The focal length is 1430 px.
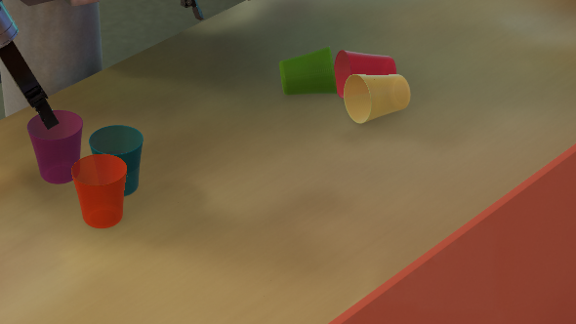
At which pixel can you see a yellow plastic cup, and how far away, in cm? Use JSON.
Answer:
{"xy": [380, 89], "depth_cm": 211.8}

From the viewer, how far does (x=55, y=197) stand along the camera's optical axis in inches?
78.01

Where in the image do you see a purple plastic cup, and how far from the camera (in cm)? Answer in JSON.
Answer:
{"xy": [59, 162], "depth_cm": 190.8}

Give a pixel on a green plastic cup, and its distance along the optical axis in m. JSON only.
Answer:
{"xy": [308, 69], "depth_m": 2.173}

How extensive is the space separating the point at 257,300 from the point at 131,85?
0.56m

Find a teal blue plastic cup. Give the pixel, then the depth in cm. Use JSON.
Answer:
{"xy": [108, 142], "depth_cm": 199.6}

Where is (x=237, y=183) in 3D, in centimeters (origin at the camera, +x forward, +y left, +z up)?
(201.4, 7.1, -3.1)

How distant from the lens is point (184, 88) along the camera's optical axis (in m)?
2.23

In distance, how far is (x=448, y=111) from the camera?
2.18 meters

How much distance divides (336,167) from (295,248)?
0.20m

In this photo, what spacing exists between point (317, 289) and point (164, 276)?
0.651ft

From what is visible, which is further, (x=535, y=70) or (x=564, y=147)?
(x=535, y=70)

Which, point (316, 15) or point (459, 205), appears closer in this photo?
point (459, 205)

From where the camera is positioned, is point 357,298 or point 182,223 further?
point 182,223

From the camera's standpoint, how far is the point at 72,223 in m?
1.93

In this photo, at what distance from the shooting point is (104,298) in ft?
5.92

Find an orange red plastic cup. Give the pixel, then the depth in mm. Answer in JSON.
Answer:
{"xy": [103, 195], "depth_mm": 1881}

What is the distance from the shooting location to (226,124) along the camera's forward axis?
214.2cm

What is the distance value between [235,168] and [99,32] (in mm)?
435

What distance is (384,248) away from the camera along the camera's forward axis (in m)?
1.90

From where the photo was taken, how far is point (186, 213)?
76.97 inches

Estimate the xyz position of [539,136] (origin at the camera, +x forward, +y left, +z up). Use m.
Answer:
(2.126, -0.373, 0.038)
